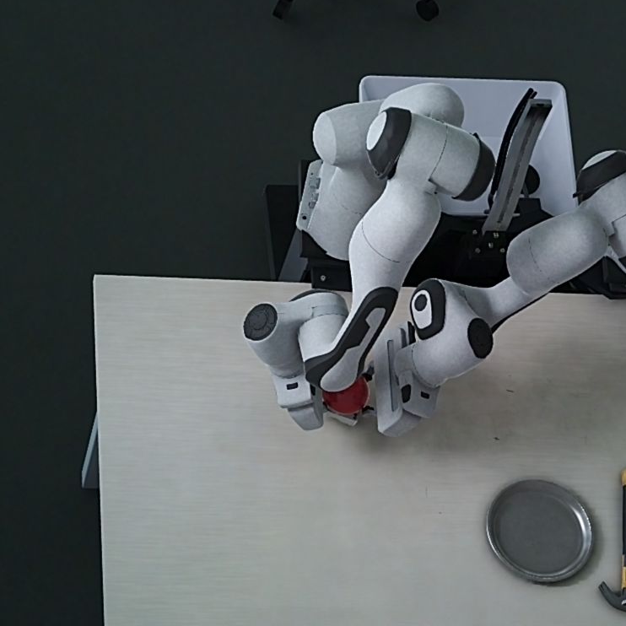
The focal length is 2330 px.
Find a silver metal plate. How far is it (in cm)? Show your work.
Position in the image: (531, 531)
Edges: (500, 491), (579, 569)
Size in the image = √((579 - 500)² + (569 - 491)²) = 111 px
True size ≈ 20.2 cm
Distance = focal length · true size / size in the image = 2330 · 20.2 / 111 = 424.0 cm
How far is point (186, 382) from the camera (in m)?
4.218
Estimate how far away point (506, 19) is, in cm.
579.1
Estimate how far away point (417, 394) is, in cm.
411.2
